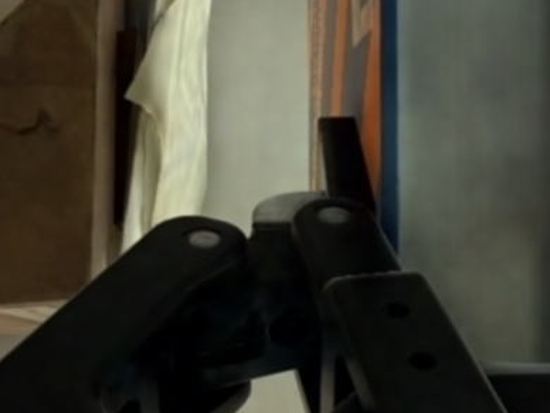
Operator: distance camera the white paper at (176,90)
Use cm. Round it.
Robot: 45 cm.
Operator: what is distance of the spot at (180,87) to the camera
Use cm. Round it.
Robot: 46 cm.
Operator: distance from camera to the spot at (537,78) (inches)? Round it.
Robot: 5 in.
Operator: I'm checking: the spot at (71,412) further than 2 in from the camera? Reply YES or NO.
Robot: YES.
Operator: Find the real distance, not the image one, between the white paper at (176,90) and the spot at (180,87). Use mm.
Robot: 14 mm.
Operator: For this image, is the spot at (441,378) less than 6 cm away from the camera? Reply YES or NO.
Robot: NO.
